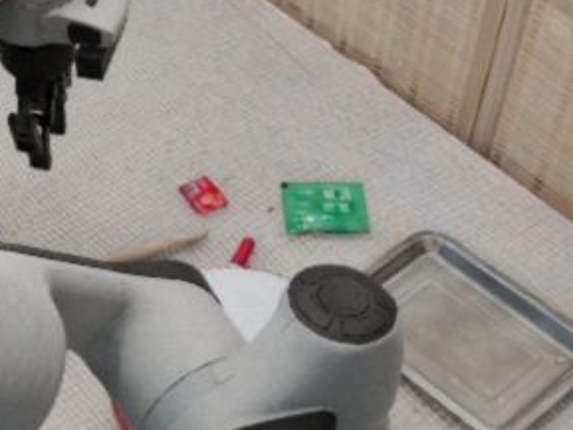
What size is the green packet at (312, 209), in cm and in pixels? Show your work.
Real size ~ 9.7 cm
Edges: (283, 209), (366, 209)
Size in pixels = 366 - 283 = 83 px
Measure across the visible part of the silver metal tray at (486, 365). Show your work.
Real size ~ 25.8 cm
Edges: (370, 261), (558, 401)
Size in pixels = sqrt((558 - 370)**2 + (401 - 261)**2) = 234 px
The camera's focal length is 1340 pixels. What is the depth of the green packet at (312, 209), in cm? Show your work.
Distance from the camera = focal length * real size / size in pixels = 1340 * 9.7 / 83 = 156.6 cm
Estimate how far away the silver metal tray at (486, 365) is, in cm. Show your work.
Distance from the camera = focal length * real size / size in pixels = 1340 * 25.8 / 234 = 147.7 cm
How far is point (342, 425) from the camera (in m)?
0.853
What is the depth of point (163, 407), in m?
0.830
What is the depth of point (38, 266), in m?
0.765
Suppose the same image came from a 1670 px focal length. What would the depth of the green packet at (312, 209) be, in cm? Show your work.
Distance from the camera = focal length * real size / size in pixels = 1670 * 9.7 / 83 = 195.2 cm
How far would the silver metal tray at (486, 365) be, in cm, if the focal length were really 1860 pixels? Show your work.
Distance from the camera = focal length * real size / size in pixels = 1860 * 25.8 / 234 = 205.1 cm
